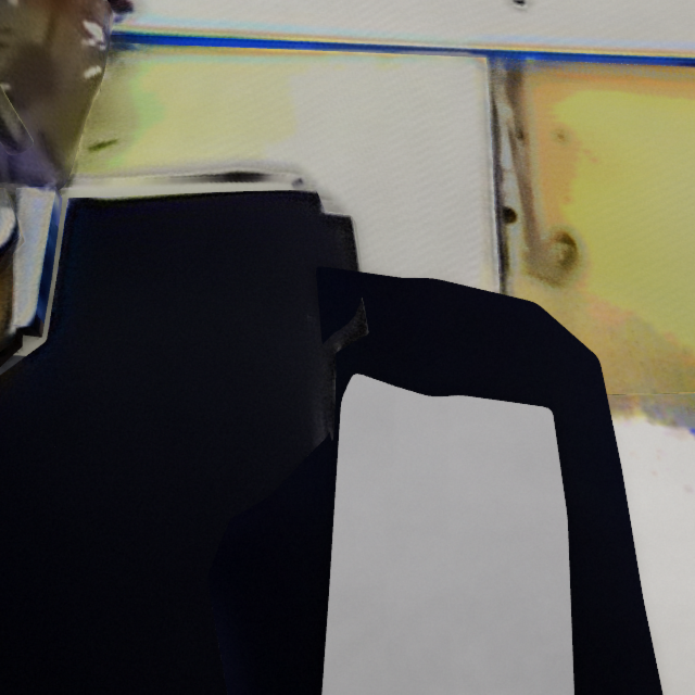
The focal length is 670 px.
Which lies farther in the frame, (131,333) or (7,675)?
(131,333)

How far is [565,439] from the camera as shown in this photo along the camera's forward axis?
452mm

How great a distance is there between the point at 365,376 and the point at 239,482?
0.112 metres

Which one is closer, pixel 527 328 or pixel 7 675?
pixel 7 675

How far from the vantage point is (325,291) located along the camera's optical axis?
50.6 cm

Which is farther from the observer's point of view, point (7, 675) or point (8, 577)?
point (8, 577)

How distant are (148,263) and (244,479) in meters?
0.200

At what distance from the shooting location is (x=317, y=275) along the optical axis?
0.512 m

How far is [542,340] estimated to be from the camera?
0.493 meters

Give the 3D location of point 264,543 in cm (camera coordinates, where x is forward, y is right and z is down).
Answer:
(40.8, -5.0, 11.9)

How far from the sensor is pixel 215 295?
19.97 inches

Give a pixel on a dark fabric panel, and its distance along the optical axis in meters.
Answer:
[251, 592], 0.394 meters

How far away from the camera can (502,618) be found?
39.1 centimetres

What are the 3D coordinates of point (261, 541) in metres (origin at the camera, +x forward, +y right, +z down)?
(0.409, -0.052, 0.118)

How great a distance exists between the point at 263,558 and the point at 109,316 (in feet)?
0.721

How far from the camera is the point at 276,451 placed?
0.440 metres

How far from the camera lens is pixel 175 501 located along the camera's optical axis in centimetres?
42.4

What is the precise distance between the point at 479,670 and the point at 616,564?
10.7 cm
